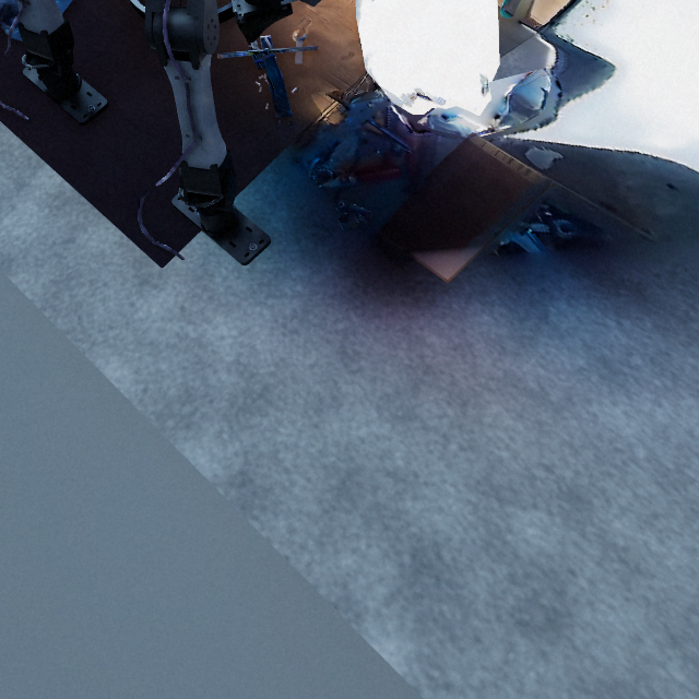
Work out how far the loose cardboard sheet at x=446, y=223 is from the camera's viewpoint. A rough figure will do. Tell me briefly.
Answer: Close to 1.6 m.
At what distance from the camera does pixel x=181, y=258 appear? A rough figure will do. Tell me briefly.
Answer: Its depth is about 1.6 m.
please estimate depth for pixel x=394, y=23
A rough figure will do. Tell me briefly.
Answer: Somewhere near 1.7 m.
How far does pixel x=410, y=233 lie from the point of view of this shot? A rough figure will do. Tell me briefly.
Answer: Roughly 1.6 m.
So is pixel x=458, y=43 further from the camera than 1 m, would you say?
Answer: Yes.
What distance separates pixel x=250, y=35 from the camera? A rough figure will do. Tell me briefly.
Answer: About 1.7 m from the camera.
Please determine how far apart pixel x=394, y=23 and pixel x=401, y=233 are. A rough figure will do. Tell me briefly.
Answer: It comes to 0.4 m.
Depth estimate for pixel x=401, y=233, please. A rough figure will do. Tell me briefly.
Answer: Around 1.6 m.
